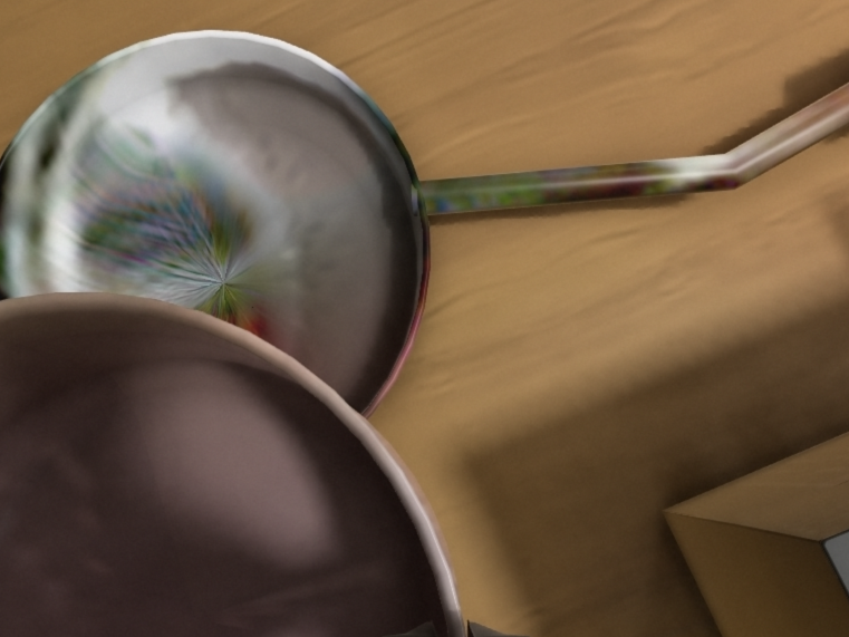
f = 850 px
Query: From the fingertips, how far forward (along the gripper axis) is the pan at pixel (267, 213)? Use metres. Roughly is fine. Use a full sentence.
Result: The fingertips would draw even with the pan at pixel (267, 213) after a forward move of 0.16 metres.
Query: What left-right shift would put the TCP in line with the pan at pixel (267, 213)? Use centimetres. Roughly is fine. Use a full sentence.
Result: Relative to the jaws, the side-to-side position of the pan at pixel (267, 213) is 7 centimetres left.
